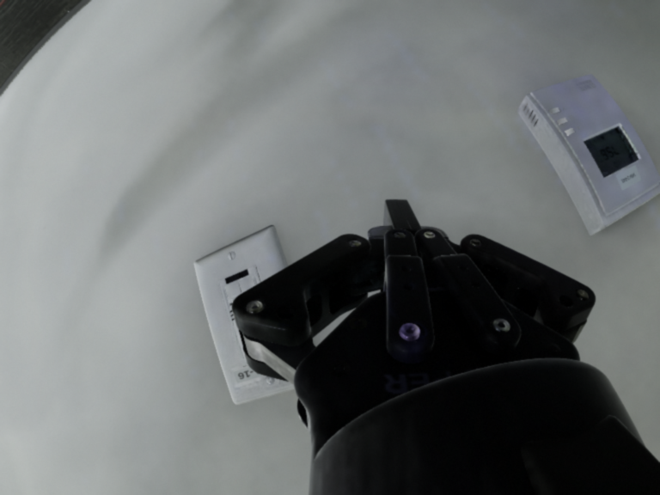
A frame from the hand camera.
dist the thermostat near (601,141) to pixel (70,191)	57 centimeters
camera-nearest of pixel (70,191) and the thermostat near (601,141)	the thermostat near (601,141)
farther object (pixel (140,221) | pixel (380,167))	pixel (140,221)
